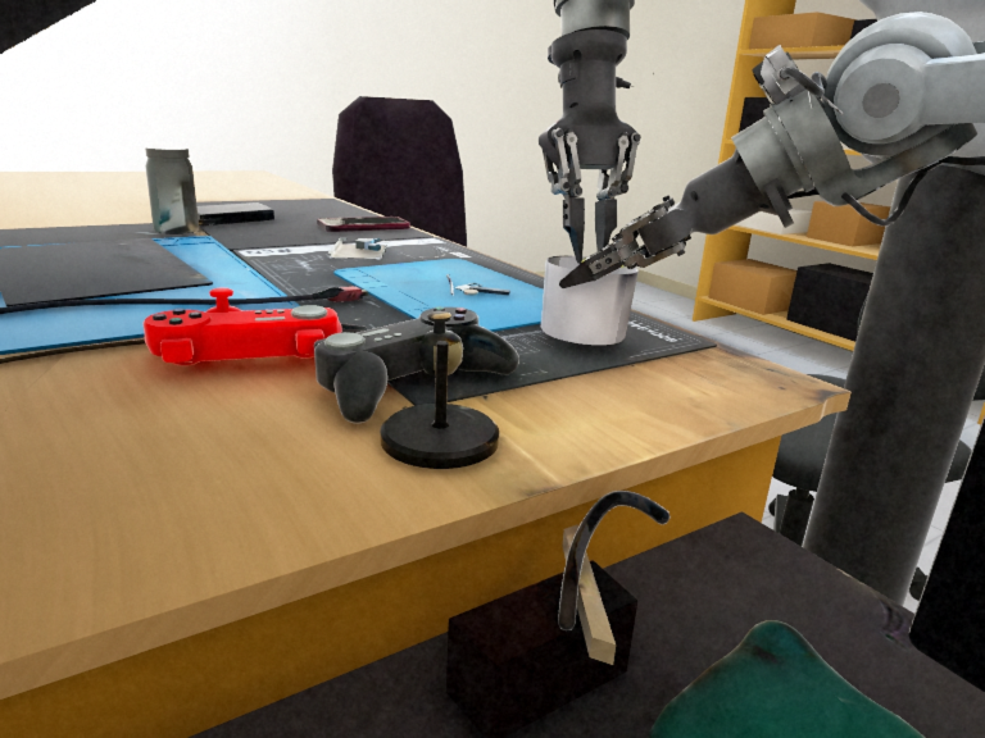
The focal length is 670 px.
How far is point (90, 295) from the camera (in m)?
0.715
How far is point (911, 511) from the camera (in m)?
0.789
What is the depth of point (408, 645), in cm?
41.0
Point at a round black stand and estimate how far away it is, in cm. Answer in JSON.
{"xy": [472, 443], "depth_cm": 43.7}
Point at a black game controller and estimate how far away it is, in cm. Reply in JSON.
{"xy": [350, 367], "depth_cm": 48.1}
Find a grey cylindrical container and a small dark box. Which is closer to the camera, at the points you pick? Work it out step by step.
Grey cylindrical container: pixel (163, 171), depth ≈ 101.7 cm
Small dark box: pixel (534, 670), depth ≈ 34.2 cm
Compare the depths: 34.2 < 101.7
Closer: small dark box
